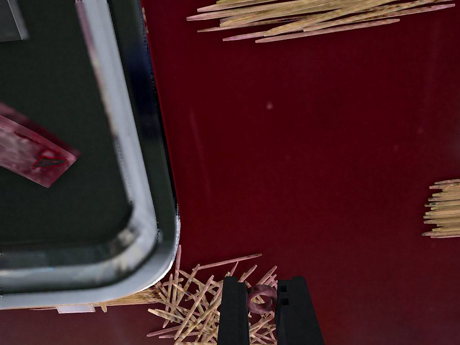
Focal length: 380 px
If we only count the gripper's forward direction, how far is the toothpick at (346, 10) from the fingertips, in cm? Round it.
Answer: approx. 4 cm
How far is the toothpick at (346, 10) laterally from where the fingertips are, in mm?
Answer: right by 24 mm
